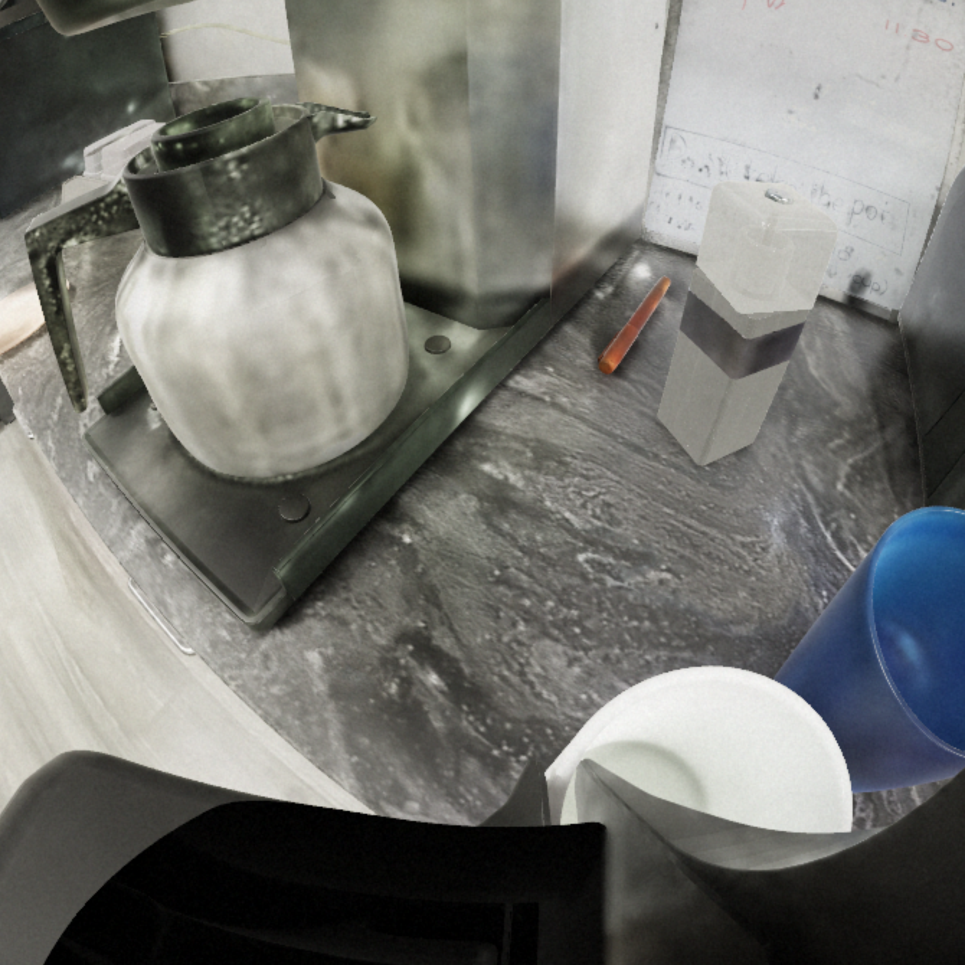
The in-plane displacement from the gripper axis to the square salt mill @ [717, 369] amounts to 10 centimetres right and 5 centimetres up.
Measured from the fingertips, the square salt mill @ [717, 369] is 21 centimetres away.
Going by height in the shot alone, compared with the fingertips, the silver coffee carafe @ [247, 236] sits higher.
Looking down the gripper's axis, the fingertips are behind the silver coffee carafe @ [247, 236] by 15 centimetres.
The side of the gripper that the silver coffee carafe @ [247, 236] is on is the left.
